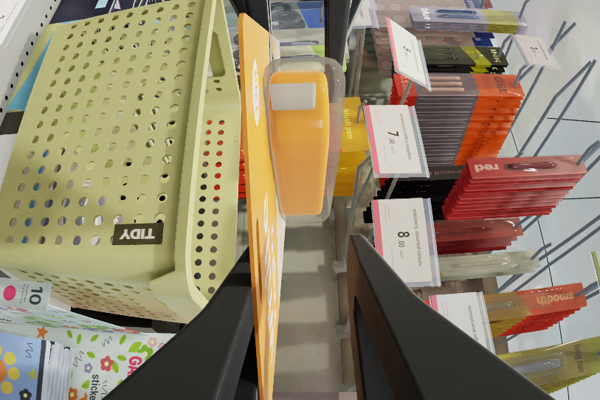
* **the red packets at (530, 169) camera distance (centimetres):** 45.5
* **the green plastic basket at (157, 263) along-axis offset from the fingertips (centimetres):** 13.2
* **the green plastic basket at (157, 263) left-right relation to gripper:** left
